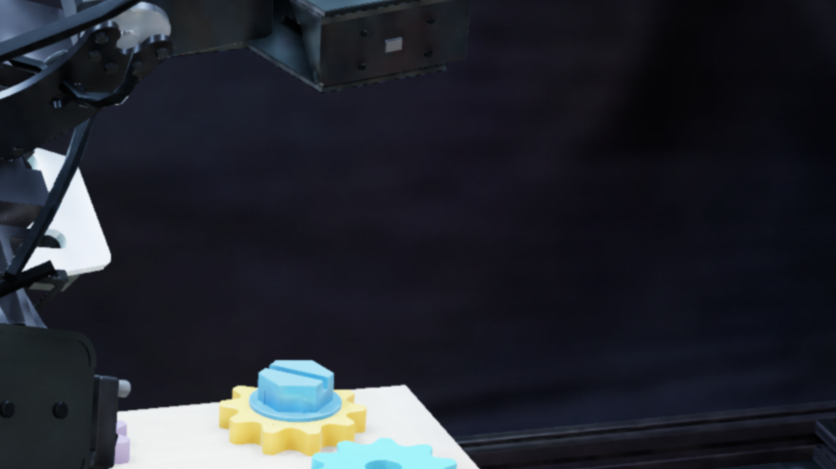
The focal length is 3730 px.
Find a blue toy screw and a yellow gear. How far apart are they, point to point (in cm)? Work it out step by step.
Blue toy screw: pixel (298, 394), depth ≈ 135.3 cm
Yellow gear: pixel (230, 414), depth ≈ 136.4 cm
Offset in the image plane ≈ 2.6 cm
Depth offset = 136.4 - 135.3 = 1.1 cm
Total distance = √(offset in the image plane² + depth offset²) = √(2.6² + 1.1²) = 2.8 cm
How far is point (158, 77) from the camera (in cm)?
154.7
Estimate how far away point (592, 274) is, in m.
1.65
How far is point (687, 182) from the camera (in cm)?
164.2
